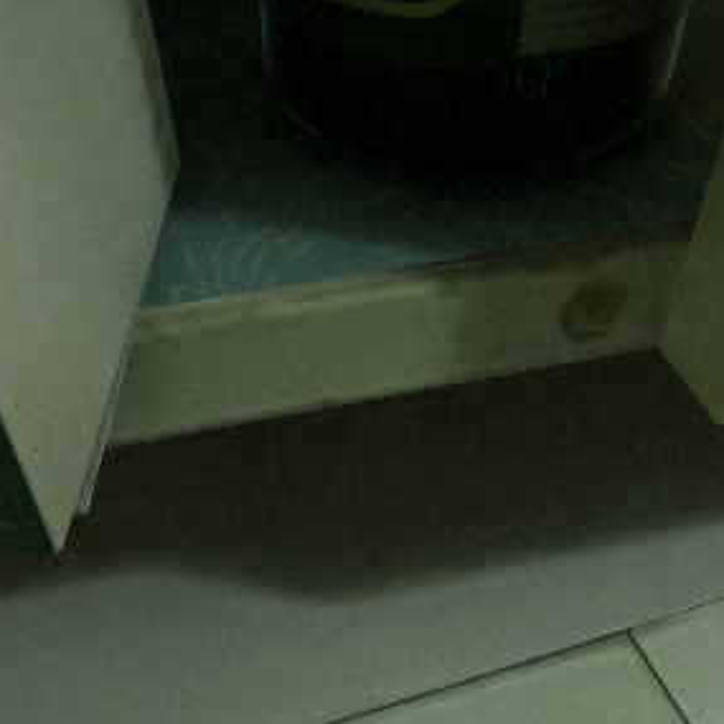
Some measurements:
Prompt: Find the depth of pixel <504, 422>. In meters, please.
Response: 0.256 m

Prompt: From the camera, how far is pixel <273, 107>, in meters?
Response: 0.175 m

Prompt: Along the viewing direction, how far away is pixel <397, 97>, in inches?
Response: 5.7 in

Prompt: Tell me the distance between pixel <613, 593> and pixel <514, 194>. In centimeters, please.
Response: 10.7 cm

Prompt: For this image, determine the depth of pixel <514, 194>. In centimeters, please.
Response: 15.2 cm

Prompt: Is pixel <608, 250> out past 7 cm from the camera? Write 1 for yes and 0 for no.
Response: 1

